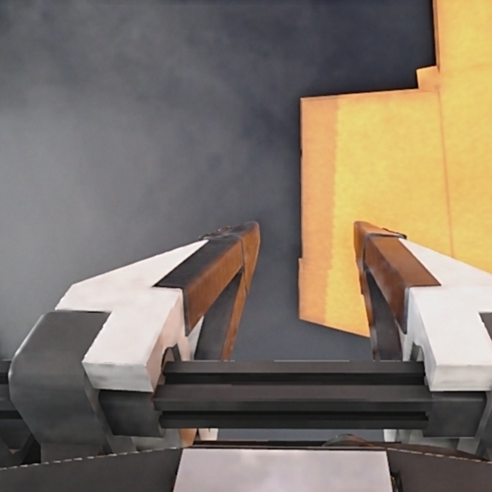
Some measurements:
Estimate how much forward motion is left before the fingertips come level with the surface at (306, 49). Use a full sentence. The fingertips would draw even with the surface at (306, 49) after a forward move of 1.6 in.
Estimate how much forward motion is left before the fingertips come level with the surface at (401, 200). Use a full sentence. The fingertips would draw even with the surface at (401, 200) after a forward move of 0.7 in.
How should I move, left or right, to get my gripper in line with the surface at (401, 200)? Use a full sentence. With the gripper as reference, the surface at (401, 200) sits to the right.
